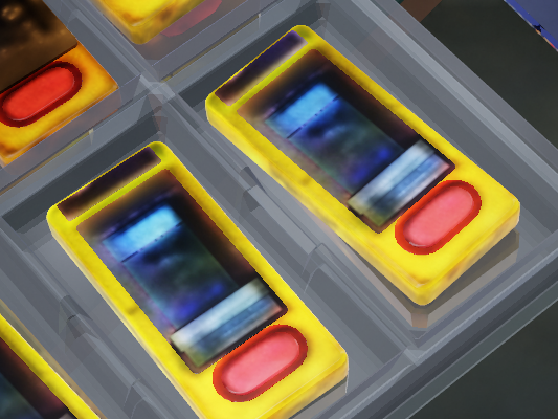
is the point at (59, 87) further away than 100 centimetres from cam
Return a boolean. False
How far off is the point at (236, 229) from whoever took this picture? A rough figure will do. Approximately 75 centimetres.
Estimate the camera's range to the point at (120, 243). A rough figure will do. 75 centimetres or so.
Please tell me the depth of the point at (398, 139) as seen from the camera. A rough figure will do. I'd say 76 centimetres.
